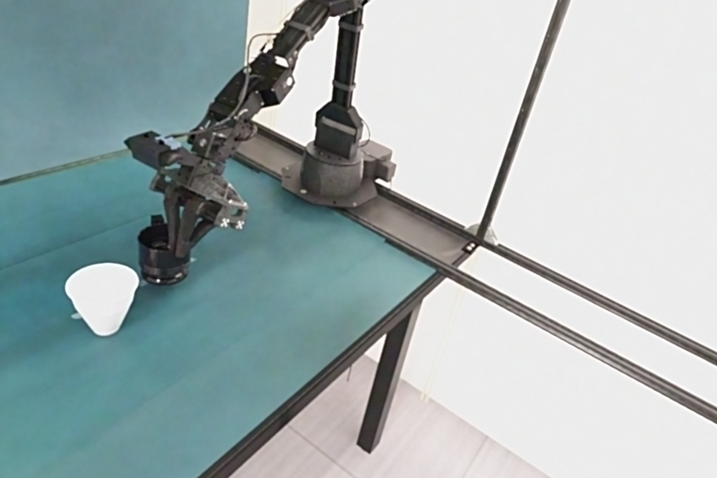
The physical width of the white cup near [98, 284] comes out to 80 mm.
